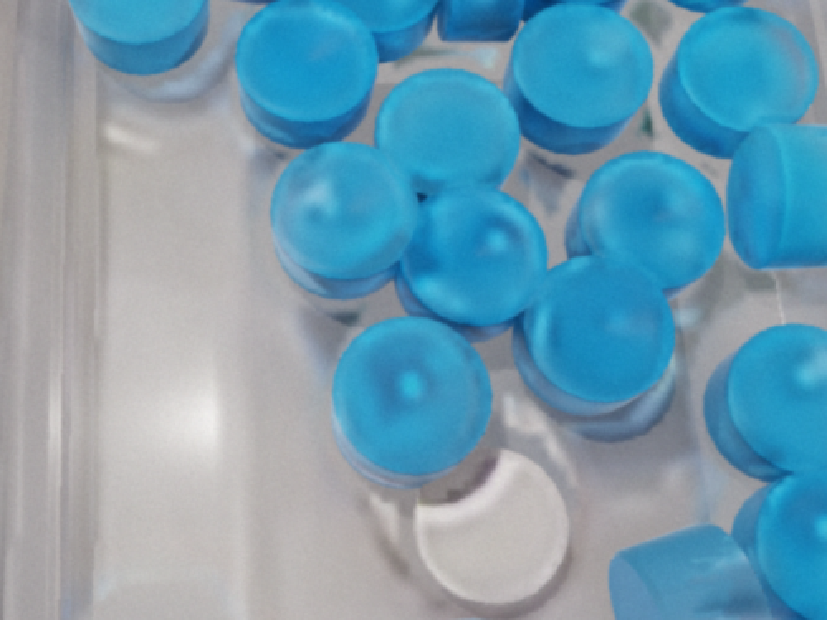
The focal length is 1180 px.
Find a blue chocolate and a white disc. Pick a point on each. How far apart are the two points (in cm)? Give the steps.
Blue chocolate: at (591, 91), depth ≈ 15.3 cm
White disc: at (500, 549), depth ≈ 14.1 cm
Difference in the image plane ≈ 5.9 cm
Depth difference = 15.3 - 14.1 = 1.2 cm
Total distance = sqrt(difference in the image plane^2 + depth difference^2) = sqrt(5.9^2 + 1.2^2) = 6.0 cm
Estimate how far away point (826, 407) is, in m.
0.142
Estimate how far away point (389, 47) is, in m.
0.160
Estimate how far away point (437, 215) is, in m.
0.148
